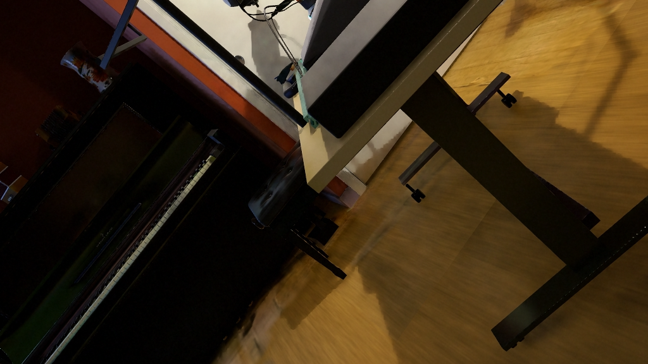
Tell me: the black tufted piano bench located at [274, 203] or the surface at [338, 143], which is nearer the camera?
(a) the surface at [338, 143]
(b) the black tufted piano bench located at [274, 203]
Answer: (a)
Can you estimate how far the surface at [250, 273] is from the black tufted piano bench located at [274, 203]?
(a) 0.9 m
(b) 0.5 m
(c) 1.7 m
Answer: (a)
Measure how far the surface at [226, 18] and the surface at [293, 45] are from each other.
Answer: 0.4 m
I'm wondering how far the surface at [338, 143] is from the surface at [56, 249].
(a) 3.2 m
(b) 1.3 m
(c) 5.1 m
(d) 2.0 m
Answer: (d)
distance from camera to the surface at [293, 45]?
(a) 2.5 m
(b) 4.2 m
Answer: (a)
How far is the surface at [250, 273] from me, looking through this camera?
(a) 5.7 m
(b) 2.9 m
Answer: (b)
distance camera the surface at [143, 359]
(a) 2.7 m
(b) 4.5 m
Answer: (a)
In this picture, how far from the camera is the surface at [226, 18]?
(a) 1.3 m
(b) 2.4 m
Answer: (b)
